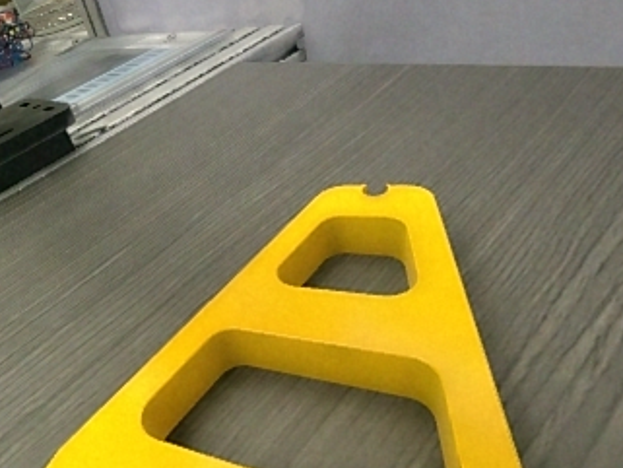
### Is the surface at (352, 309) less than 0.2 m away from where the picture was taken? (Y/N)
Y

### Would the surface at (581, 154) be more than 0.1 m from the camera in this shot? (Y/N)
Y

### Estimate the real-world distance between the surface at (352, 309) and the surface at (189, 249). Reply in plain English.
0.082 m or so.

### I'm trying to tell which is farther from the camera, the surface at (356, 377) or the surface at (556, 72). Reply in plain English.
Probably the surface at (556, 72).

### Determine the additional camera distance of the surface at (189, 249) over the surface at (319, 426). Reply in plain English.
Around 0.067 m, I think.

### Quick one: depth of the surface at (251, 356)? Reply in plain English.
It's about 0.121 m away.

